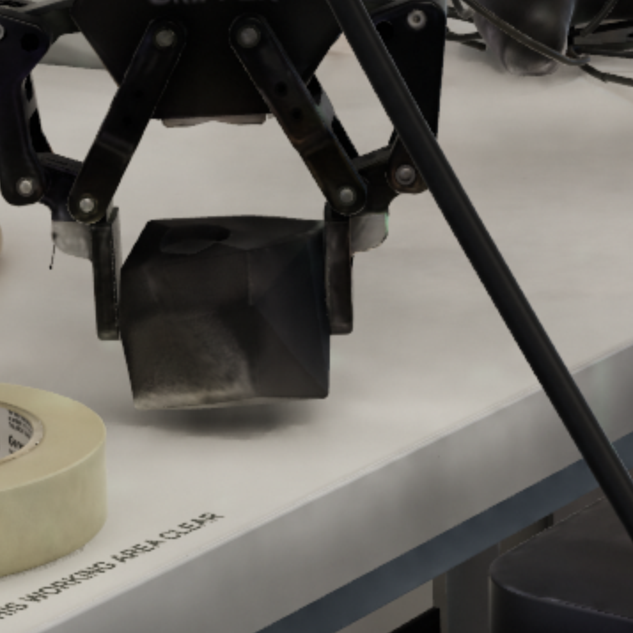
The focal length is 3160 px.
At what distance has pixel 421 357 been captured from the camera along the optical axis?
40.71 inches

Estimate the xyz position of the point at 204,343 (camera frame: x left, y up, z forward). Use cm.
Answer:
(3.3, -0.8, 93.6)

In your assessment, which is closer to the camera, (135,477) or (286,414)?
(135,477)

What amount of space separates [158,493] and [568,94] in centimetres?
60.0

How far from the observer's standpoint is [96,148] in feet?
3.080

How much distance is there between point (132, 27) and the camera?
0.930 m

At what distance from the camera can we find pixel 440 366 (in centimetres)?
102.4

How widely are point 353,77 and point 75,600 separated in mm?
717

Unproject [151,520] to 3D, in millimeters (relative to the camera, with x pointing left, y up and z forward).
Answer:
(46, -57, 878)

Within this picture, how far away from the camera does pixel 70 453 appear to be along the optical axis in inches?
33.69

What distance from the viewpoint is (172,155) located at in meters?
1.340

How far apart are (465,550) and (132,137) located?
0.212m

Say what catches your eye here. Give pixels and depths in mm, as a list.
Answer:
- small black block (224, 323): 930 mm

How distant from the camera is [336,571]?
0.911 meters

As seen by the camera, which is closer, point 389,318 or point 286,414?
point 286,414

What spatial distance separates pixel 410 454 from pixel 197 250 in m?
0.088

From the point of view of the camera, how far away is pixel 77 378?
1.015 m

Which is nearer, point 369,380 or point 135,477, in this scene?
point 135,477
